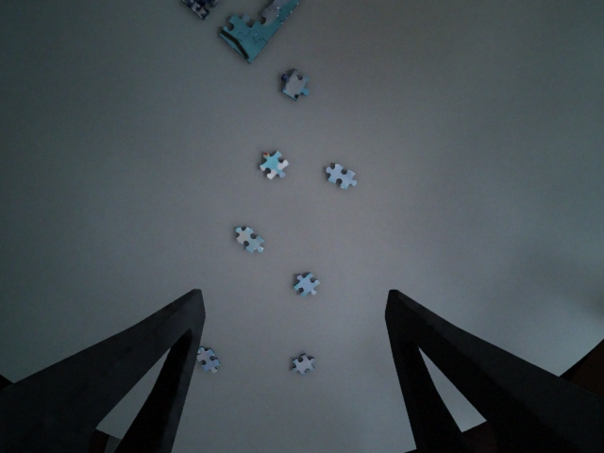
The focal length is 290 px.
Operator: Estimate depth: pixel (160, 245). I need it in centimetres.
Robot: The camera is 25.3 cm from pixel (160, 245).
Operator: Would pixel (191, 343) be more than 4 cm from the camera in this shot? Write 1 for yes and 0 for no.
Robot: 1
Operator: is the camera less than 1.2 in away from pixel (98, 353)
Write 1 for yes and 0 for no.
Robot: 0
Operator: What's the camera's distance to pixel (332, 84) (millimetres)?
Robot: Around 240 mm.
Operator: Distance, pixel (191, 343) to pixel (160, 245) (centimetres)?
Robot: 17.4 cm or so.
